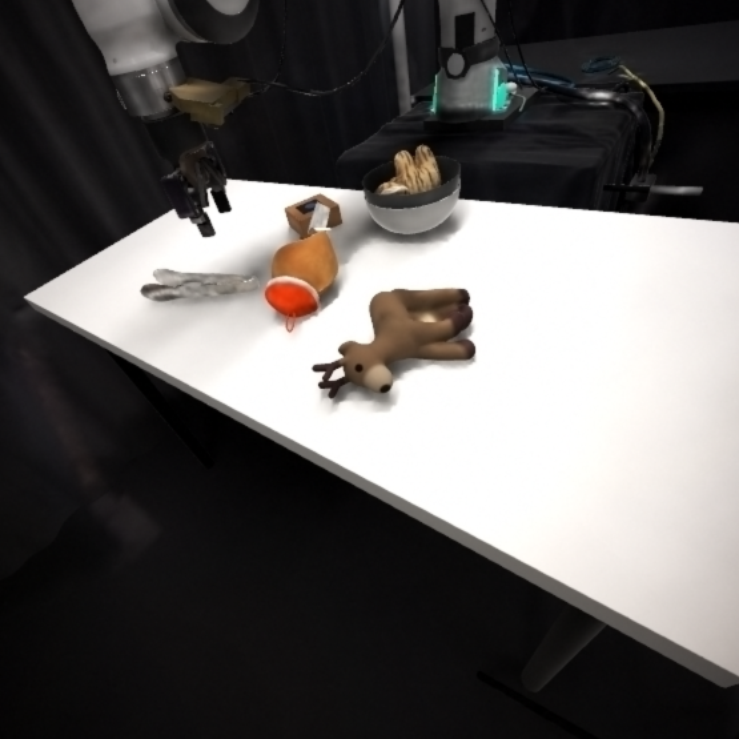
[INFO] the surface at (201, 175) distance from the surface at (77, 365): 88.2cm.
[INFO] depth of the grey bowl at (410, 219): 67.6cm.
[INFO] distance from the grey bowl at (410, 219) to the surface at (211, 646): 109.1cm.
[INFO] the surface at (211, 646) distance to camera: 98.4cm.
